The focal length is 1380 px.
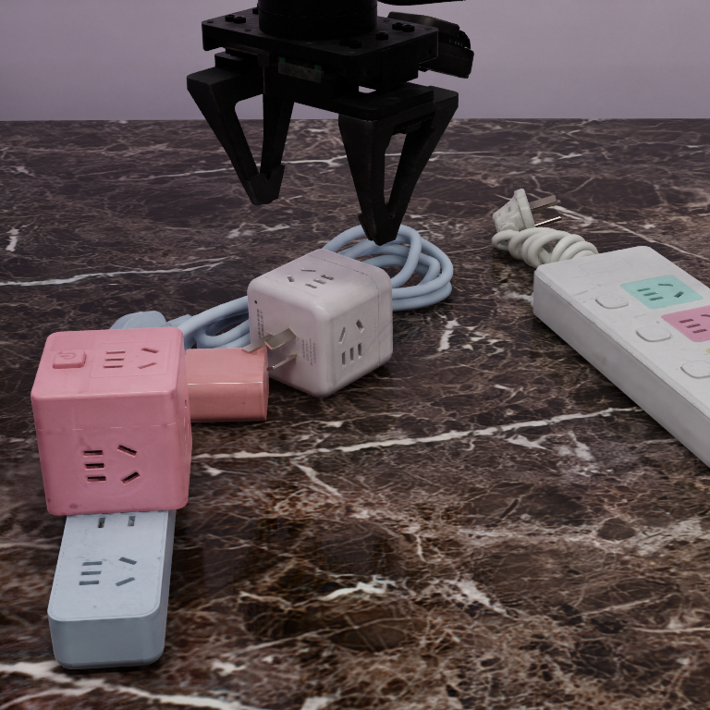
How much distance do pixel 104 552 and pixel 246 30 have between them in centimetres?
25.8

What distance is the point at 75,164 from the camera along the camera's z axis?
1.055 meters

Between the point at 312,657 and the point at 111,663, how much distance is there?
3.10 inches

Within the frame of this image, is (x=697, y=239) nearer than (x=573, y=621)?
No

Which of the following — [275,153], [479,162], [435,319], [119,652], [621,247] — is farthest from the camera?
[479,162]

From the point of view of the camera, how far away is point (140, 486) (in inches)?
22.97

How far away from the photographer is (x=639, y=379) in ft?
2.310

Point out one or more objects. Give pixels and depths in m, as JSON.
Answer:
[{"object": "white power strip", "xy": [655, 347], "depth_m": 0.706}, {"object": "blue power strip", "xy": [123, 616], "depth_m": 0.529}, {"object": "pink cube plug", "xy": [94, 438], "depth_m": 0.571}, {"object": "white cube plug", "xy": [311, 340], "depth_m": 0.710}]

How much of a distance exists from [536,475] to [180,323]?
220mm

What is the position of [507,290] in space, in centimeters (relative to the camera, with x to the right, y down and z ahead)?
(9.2, -3.9, 84.0)

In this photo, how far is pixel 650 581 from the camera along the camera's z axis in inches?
23.05

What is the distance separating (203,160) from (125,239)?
0.506 feet

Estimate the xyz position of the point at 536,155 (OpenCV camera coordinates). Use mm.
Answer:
(138, -151, 1046)

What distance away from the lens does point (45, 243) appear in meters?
0.922

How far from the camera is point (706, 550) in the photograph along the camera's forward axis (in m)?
0.604

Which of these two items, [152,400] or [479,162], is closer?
[152,400]

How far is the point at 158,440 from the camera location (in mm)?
573

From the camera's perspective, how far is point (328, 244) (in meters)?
0.810
